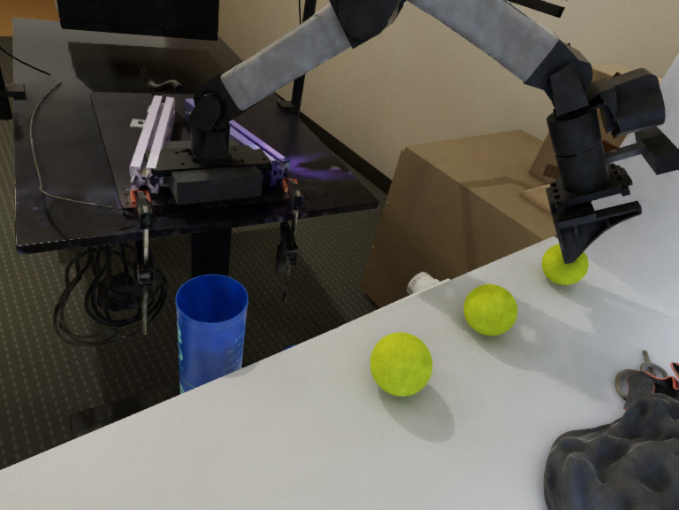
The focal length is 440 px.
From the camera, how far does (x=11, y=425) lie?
44.00 inches

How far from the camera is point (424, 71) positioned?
205.6 cm

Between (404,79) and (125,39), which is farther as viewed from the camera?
(404,79)

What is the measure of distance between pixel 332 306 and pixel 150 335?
0.639m

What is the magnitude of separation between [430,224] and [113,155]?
910mm

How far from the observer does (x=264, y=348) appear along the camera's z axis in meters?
1.462

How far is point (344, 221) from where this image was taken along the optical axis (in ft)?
7.069

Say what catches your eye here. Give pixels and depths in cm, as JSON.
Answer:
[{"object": "tennis ball", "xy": [485, 307], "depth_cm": 53.6}]

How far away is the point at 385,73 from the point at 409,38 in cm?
22.1

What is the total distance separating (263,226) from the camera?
1995mm

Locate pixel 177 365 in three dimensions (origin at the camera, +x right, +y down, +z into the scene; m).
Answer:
(-0.495, 0.336, 1.348)

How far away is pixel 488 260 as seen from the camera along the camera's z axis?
4.054 feet

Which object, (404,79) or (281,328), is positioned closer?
(281,328)

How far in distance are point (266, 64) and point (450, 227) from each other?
0.845 metres

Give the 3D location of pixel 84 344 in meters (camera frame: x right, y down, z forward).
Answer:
(-0.505, 0.178, 0.875)

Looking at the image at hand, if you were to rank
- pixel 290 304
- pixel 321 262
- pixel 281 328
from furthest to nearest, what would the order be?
1. pixel 321 262
2. pixel 290 304
3. pixel 281 328

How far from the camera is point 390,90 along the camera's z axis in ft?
7.399

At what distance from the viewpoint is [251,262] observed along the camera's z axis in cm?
178.5
